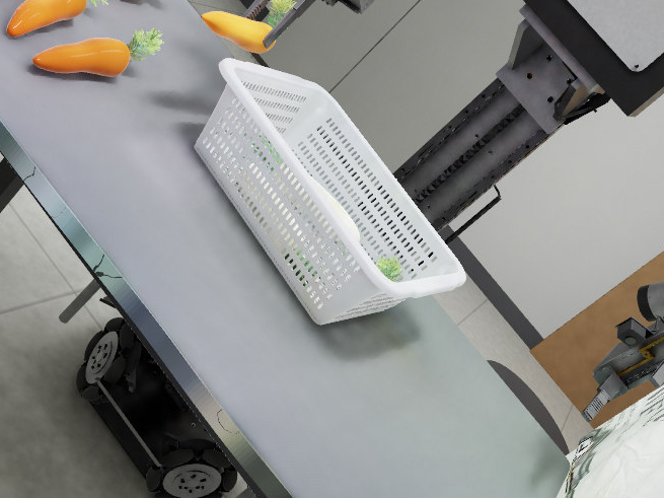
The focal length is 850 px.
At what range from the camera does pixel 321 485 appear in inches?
29.29

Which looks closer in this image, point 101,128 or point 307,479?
point 307,479

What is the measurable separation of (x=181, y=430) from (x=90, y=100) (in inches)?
34.11

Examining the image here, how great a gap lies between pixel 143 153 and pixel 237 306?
0.204m

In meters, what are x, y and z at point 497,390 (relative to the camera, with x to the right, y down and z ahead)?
(0.231, 0.198, 1.189)

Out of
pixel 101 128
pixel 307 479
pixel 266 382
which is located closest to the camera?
pixel 307 479

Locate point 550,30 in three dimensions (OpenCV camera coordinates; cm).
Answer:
(31.2, -31.1, 122.3)

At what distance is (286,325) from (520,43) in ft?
2.239

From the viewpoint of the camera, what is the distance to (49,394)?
161.3 centimetres

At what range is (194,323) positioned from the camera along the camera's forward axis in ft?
2.512

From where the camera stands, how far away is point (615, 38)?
3.898 feet

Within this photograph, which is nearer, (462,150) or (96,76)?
(96,76)

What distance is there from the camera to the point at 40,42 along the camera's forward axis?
90.1cm

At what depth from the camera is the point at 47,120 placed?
81.1cm

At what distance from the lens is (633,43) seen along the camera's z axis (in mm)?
1181

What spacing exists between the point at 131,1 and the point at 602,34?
2.144 feet

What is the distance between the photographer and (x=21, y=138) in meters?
0.760

